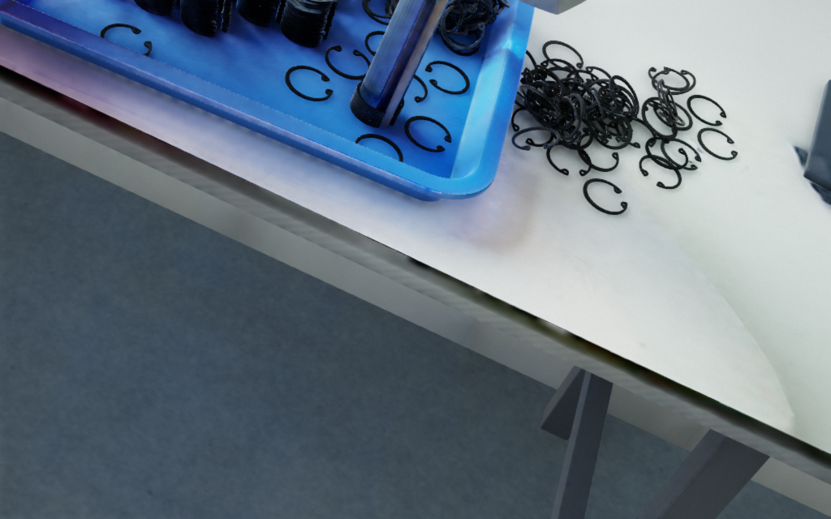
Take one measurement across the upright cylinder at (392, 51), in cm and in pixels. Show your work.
Actual size ≈ 3.2 cm
Edge pixels: (378, 45), (419, 64)
Size in the image = √((419 − 378)² + (64 − 45)²) = 45 px
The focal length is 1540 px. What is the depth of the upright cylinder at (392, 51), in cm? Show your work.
Depth = focal length × actual size ÷ size in the image = 1540 × 3.2 ÷ 45 = 109.5 cm
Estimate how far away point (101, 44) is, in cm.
101.0
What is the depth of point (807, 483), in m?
2.048
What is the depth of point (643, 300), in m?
1.084
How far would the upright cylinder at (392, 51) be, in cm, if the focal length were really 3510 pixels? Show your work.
Depth = focal length × actual size ÷ size in the image = 3510 × 3.2 ÷ 45 = 249.6 cm
